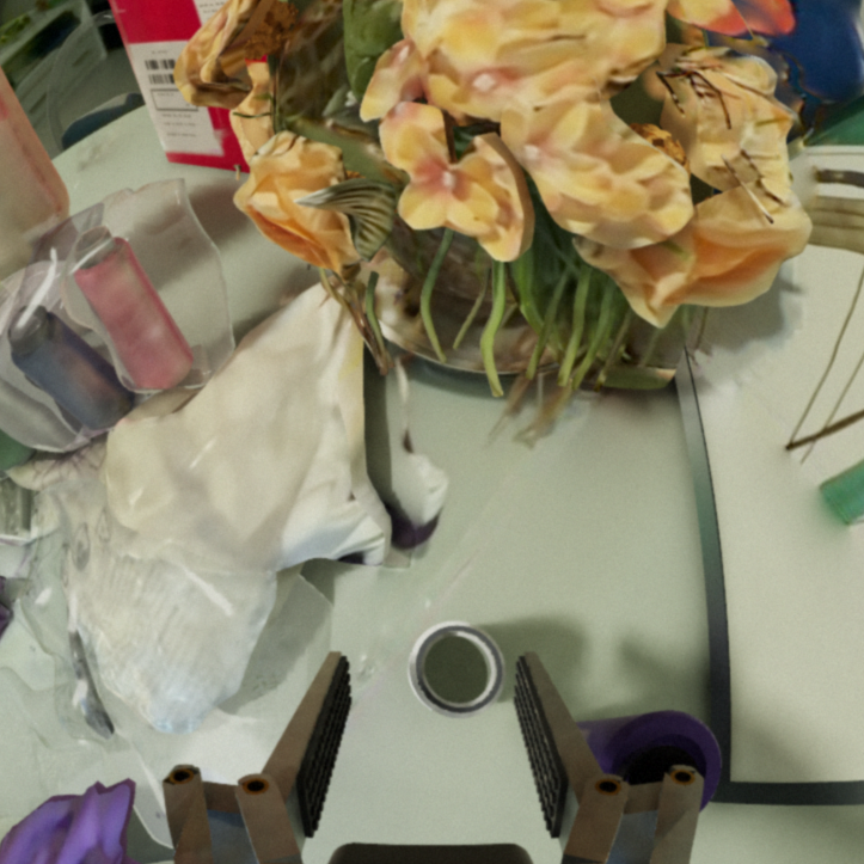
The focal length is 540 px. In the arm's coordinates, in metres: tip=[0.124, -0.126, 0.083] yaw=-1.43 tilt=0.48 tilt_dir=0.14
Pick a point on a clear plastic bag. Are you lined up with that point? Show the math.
Clear plastic bag: at (30, 755)
Going straight down, the gripper lands at: (433, 676)
Gap right in the image ≈ -0.291 m
Gap up in the image ≈ -0.080 m
Image right, in the arm's axes = (cos(yaw), sin(yaw)) = (cos(-1.43), sin(-1.43)) = (0.140, -0.990)
Image up, in the arm's axes = (-sin(yaw), cos(yaw)) = (0.990, 0.140)
Move = gap right * image right + gap up * image up = -0.291 * (0.140, -0.990) + (-0.080) * (0.990, 0.140) = (-0.120, 0.277) m
Target = tip + move = (0.124, -0.126) + (-0.120, 0.277) = (0.004, 0.151) m
Distance to move = sqrt((-0.120)^2 + 0.277^2) = 0.302 m
Lined up (within 0.02 m)? 0.302 >= 0.02, so no
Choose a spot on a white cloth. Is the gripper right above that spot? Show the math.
White cloth: at (312, 495)
Going straight down, the gripper lands at: (433, 676)
Gap right in the image ≈ -0.068 m
Gap up in the image ≈ 0.099 m
Image right, in the arm's axes = (cos(yaw), sin(yaw)) = (cos(-1.43), sin(-1.43)) = (0.140, -0.990)
Image up, in the arm's axes = (-sin(yaw), cos(yaw)) = (0.990, 0.140)
Move = gap right * image right + gap up * image up = -0.068 * (0.140, -0.990) + 0.099 * (0.990, 0.140) = (0.088, 0.081) m
Target = tip + move = (0.124, -0.126) + (0.088, 0.081) = (0.212, -0.045) m
Distance to move = sqrt(0.088^2 + 0.081^2) = 0.120 m
Lined up (within 0.02 m)? 0.120 >= 0.02, so no
